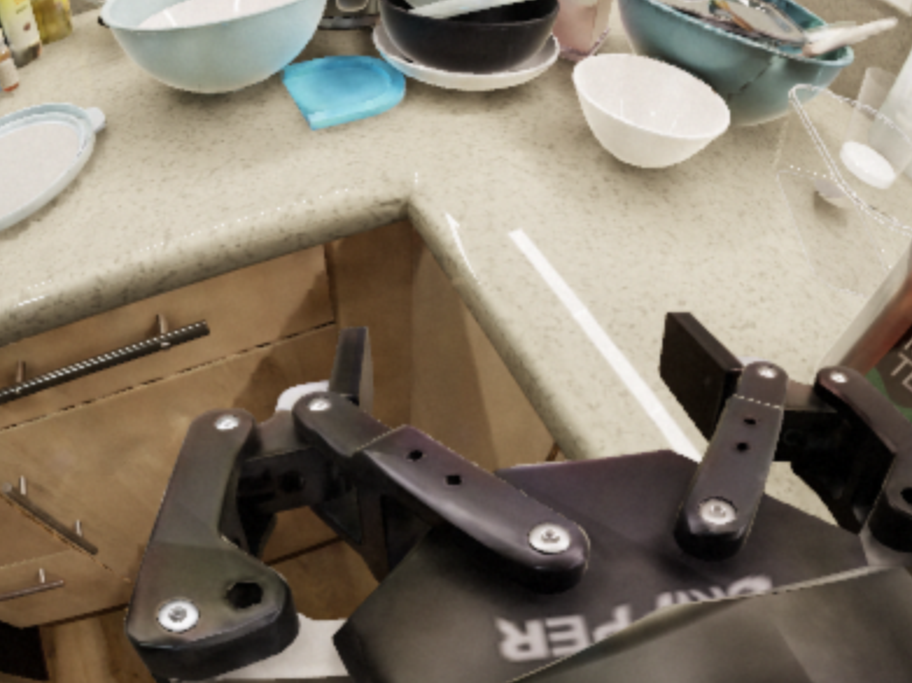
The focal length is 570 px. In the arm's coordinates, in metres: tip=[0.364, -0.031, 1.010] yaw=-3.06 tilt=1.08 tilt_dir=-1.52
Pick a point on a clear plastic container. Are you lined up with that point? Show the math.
Clear plastic container: pixel (847, 234)
Going straight down, the gripper lands at: (421, 647)
Error right in the image ≈ 0.262 m
Error up in the image ≈ 0.114 m
Image right, in the arm's axes = (cos(yaw), sin(yaw)) = (cos(-3.06), sin(-3.06)) = (-0.997, -0.082)
Image up, in the arm's axes = (-sin(yaw), cos(yaw)) = (0.082, -0.997)
Move = error right · image right + error up · image up = 0.262 · (-0.997, -0.082) + 0.114 · (0.082, -0.997) = (-0.252, -0.135) m
New position = tip + move = (0.364, -0.031) + (-0.252, -0.135) = (0.112, -0.166) m
Distance to move = √((-0.252)² + (-0.135)²) = 0.286 m
Lined up (within 0.02 m)? 0.286 ≥ 0.02, so no
